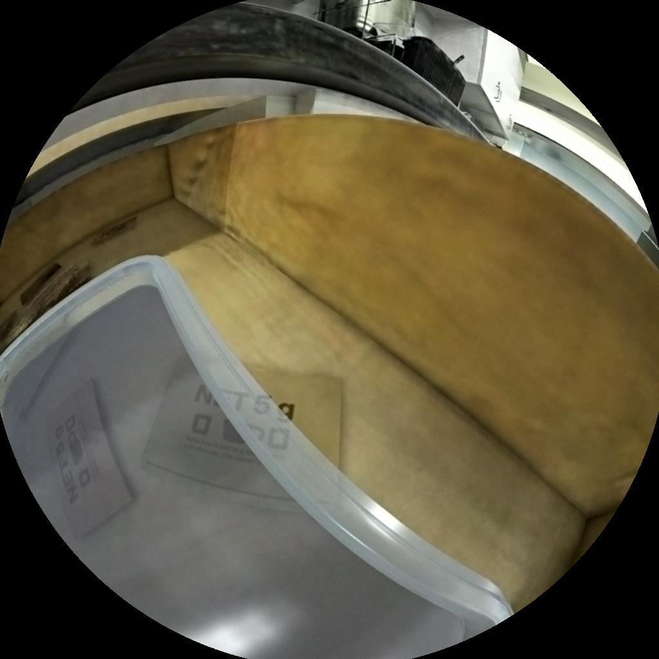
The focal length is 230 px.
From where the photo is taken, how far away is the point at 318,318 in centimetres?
10.1

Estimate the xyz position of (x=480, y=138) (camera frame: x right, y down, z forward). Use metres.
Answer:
(0.270, -0.343, 0.255)

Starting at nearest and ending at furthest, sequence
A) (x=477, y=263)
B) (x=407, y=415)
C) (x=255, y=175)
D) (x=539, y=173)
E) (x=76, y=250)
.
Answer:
(x=539, y=173), (x=477, y=263), (x=407, y=415), (x=255, y=175), (x=76, y=250)

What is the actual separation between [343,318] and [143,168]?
1.037ft

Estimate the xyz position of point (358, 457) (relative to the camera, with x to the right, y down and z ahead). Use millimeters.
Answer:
(9, 39, 64)

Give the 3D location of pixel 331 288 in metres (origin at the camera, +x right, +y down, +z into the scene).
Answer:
(0.001, -0.017, 0.099)

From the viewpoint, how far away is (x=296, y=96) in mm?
100

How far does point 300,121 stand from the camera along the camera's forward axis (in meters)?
0.061

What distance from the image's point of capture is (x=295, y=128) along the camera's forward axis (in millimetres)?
64

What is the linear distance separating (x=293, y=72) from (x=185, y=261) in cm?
13.7

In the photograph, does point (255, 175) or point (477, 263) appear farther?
point (255, 175)

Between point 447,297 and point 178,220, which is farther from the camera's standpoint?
point 178,220

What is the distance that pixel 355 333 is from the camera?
97 millimetres

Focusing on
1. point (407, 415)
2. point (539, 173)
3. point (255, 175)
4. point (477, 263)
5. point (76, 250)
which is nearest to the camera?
point (539, 173)

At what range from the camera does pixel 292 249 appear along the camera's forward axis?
0.105 m

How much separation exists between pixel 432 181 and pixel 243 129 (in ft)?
0.330

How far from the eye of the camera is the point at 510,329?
5.0 centimetres

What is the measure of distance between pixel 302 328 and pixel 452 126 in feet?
1.026

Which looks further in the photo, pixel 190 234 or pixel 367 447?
pixel 190 234

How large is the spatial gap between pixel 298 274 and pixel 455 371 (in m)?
0.082

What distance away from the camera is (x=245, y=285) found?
0.113 m

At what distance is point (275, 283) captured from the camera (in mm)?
115

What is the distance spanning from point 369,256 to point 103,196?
32.9 centimetres
